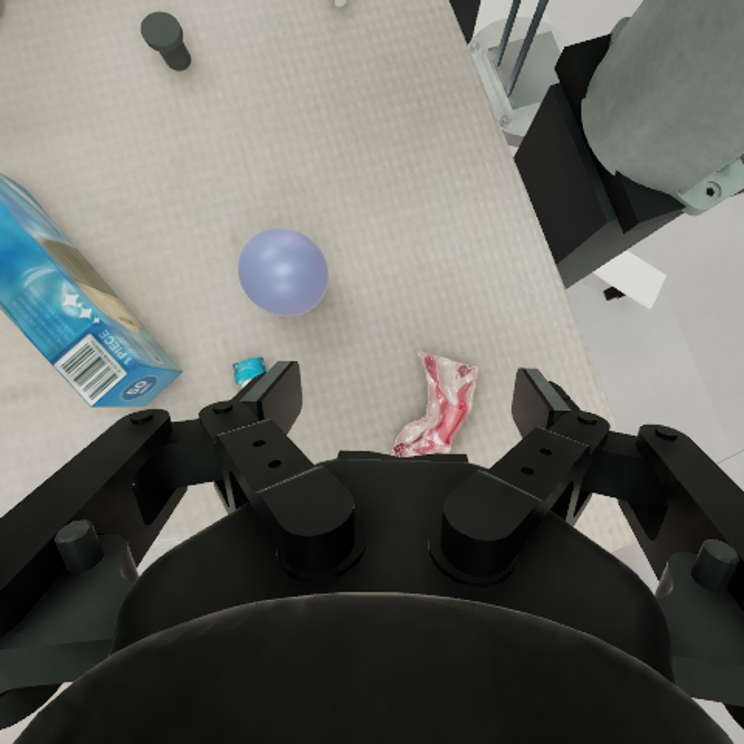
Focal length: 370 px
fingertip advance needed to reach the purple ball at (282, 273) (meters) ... 0.112
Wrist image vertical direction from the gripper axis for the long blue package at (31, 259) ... up
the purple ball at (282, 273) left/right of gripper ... left
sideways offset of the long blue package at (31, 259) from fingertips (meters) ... left 0.249
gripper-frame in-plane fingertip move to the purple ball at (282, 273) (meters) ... left 0.086, up 0.028
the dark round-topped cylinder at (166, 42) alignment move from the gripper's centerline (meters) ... left 0.194, up 0.189
